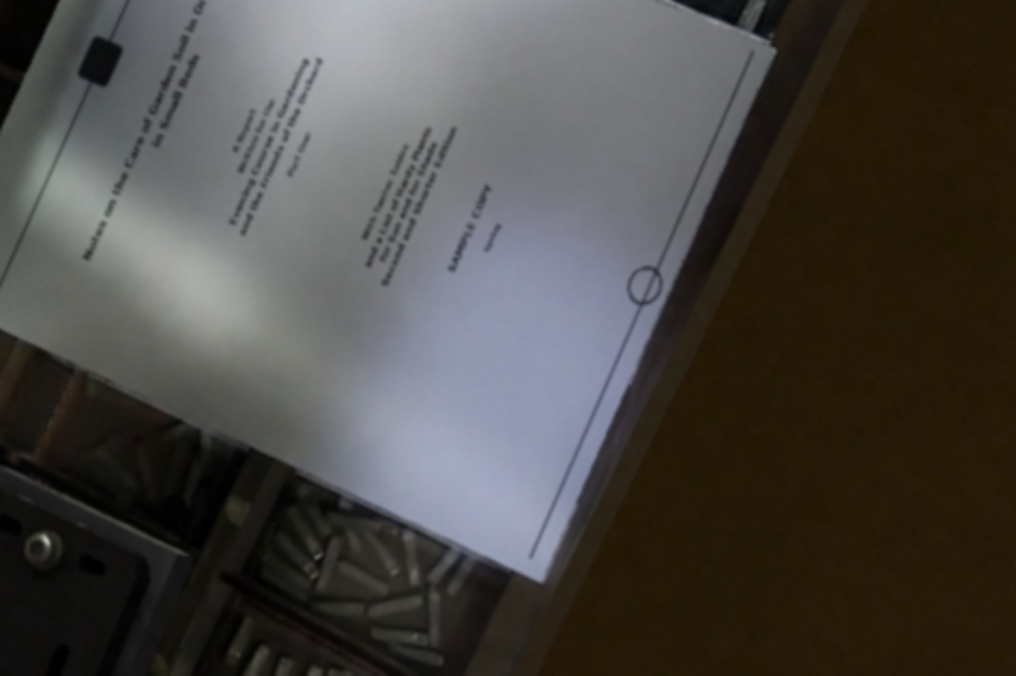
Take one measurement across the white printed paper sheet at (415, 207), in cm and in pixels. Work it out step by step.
True size ≈ 27.9 cm
Opposite edges: (41, 41), (657, 315)
Size in the image = √((657 - 41)² + (315 - 41)²) = 674 px
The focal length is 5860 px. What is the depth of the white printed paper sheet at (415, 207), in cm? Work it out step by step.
Depth = focal length · true size / size in the image = 5860 · 27.9 / 674 = 242.6 cm
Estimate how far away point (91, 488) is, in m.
2.37
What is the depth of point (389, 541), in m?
2.32
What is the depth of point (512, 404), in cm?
228.3
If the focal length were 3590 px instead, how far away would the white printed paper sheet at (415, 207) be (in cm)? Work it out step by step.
Depth = focal length · true size / size in the image = 3590 · 27.9 / 674 = 148.6 cm
